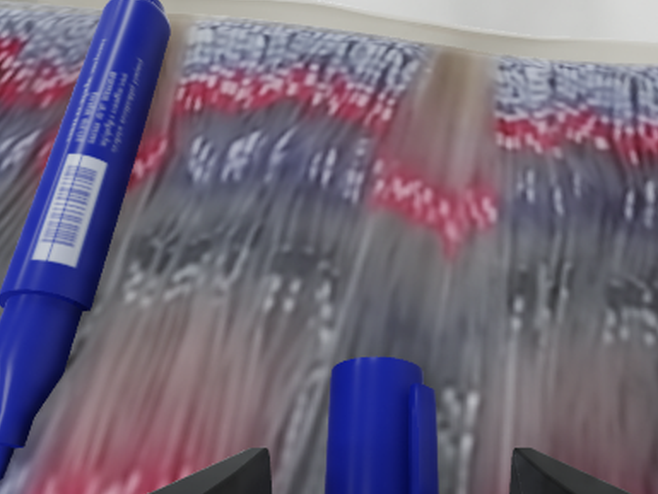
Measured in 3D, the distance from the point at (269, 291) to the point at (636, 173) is 9cm.
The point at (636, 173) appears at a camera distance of 13cm.
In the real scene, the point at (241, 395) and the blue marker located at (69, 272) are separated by 4cm, point to point.
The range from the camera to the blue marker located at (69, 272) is 11cm.
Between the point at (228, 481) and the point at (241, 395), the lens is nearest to the point at (228, 481).
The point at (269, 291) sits 12cm from the camera.
